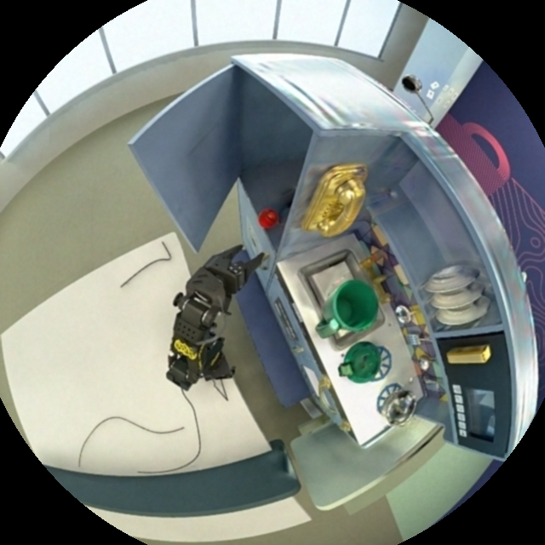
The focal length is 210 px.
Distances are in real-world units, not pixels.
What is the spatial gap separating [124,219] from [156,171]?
1.73 metres

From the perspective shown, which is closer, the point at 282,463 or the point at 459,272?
the point at 459,272

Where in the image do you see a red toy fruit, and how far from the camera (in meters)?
[271,214], 0.422 meters

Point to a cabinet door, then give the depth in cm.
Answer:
(203,150), 28.1 cm

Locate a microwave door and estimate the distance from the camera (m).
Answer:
(468, 360), 0.159 m

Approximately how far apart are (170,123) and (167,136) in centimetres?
1.7

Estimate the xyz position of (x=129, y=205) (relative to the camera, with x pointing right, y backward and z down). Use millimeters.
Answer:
(-1283, -1483, -601)

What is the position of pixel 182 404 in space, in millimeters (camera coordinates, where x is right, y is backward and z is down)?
(-267, -487, 391)

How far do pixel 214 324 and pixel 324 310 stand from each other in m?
0.36

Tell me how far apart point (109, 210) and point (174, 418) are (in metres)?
1.88

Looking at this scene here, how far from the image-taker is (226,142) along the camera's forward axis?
34.4 centimetres

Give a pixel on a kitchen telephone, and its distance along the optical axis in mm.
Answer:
(316, 209), 269 mm

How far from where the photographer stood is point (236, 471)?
0.39 metres

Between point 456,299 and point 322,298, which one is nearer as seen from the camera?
point 456,299

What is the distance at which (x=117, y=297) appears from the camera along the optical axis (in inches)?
21.92

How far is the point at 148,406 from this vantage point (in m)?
0.47

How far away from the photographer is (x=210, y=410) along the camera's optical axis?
49.2 centimetres

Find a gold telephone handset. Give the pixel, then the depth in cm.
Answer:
(352,195), 21.7 cm

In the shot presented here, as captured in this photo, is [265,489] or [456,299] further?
[265,489]

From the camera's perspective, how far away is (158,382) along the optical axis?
49.8 centimetres

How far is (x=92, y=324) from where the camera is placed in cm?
51.6

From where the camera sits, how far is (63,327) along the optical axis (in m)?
0.49
